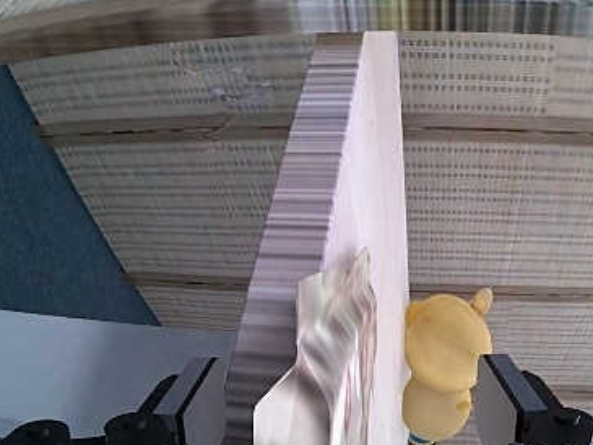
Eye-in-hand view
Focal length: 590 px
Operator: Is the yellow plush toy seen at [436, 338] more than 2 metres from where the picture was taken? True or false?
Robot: False.
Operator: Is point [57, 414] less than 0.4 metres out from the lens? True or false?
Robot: True.
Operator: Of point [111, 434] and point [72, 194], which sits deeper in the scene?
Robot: Point [72, 194].
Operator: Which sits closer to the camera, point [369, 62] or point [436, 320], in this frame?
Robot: Point [369, 62].
